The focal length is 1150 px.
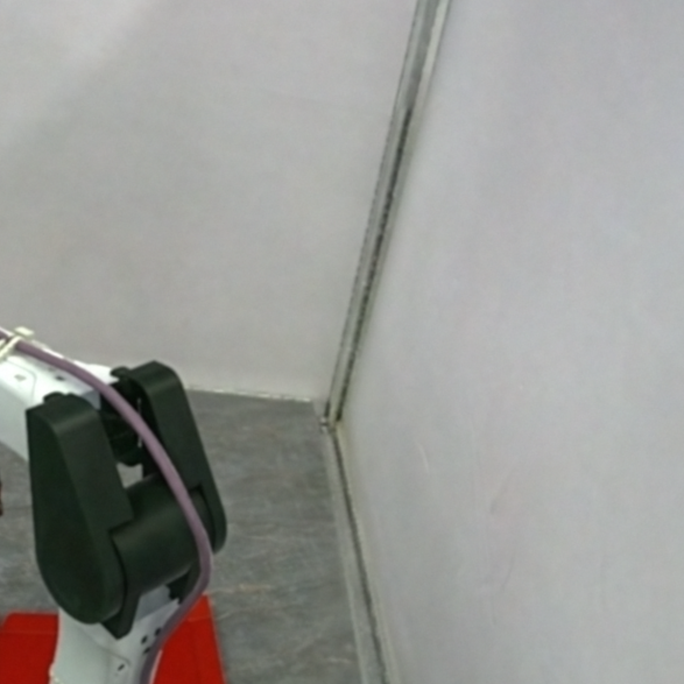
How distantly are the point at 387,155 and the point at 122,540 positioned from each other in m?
0.837

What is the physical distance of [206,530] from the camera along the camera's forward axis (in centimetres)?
67.0

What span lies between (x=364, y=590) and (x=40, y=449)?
74.2 centimetres

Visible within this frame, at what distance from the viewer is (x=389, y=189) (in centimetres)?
141.0

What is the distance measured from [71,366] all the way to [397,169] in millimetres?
810

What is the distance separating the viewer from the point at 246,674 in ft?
3.612

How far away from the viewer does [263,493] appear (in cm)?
134.9

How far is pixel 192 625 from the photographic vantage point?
112.6 centimetres

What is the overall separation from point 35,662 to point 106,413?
51.1 centimetres

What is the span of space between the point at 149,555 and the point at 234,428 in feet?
2.674

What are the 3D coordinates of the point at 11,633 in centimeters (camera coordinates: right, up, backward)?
(-30.9, -27.2, -107.9)

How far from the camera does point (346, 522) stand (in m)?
1.387

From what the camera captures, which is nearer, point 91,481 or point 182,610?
point 91,481

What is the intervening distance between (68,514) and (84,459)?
0.032 meters

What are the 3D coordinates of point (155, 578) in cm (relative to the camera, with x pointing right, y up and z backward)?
(-10.5, -13.3, -64.7)

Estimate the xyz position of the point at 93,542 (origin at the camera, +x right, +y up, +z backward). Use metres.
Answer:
(-0.132, -0.107, -0.613)

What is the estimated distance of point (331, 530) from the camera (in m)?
1.314

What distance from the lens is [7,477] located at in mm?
1285

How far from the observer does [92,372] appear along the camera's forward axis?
26.46 inches
